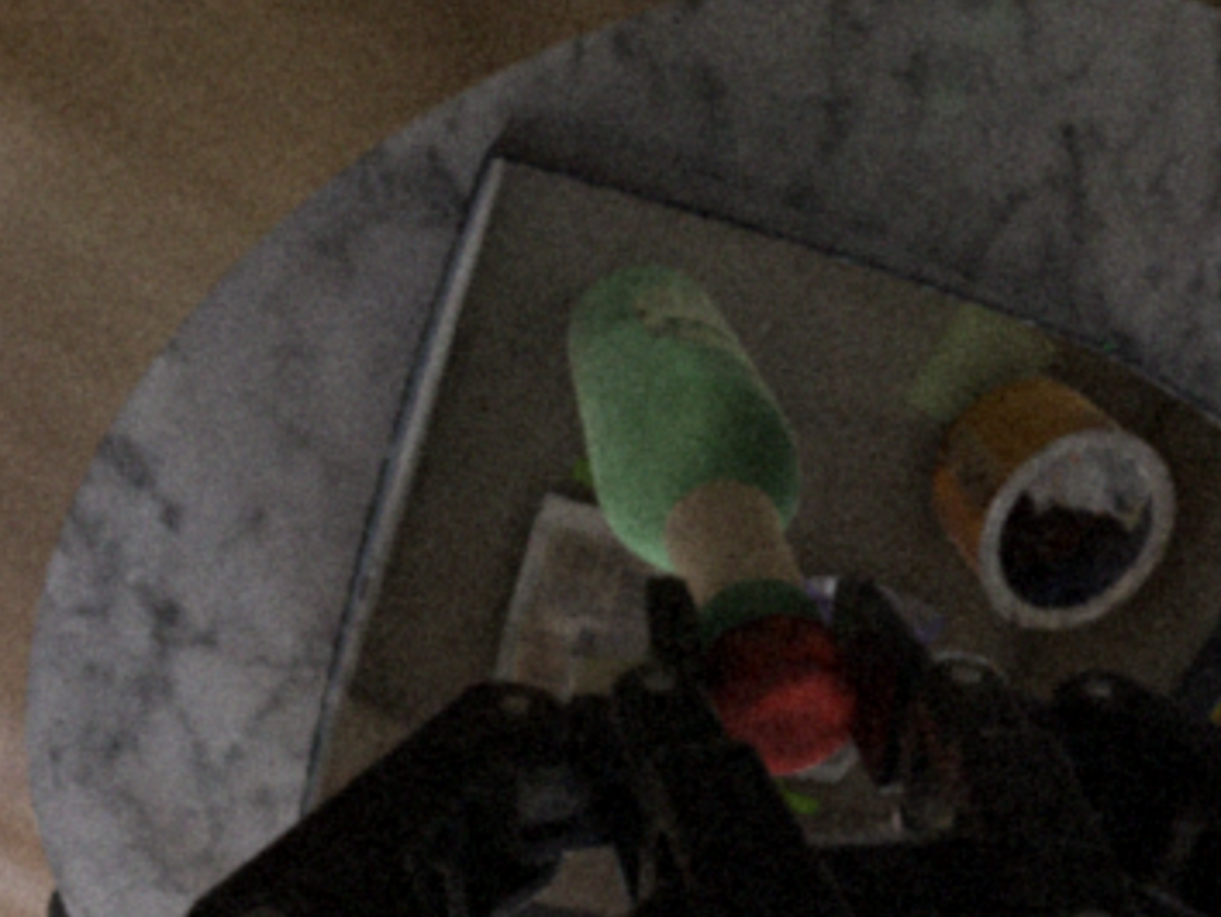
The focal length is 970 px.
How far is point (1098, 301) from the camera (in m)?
0.349
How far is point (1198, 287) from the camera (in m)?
0.345
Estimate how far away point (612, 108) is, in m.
0.323
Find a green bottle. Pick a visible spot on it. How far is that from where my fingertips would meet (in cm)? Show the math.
Where the fingertips would meet: pixel (755, 626), depth ≈ 16.9 cm
Green bottle: pixel (646, 411), depth ≈ 21.3 cm
Ahead = object depth − fingertip depth = 21.3 − 16.9 = 4.4 cm
Right of the fingertips ≈ -1.5 cm
Down from the fingertips ≈ -4.1 cm
Distance = √(ahead² + right² + down²) = √(4.4² + (-1.5)² + (-4.1)²) = 6.2 cm
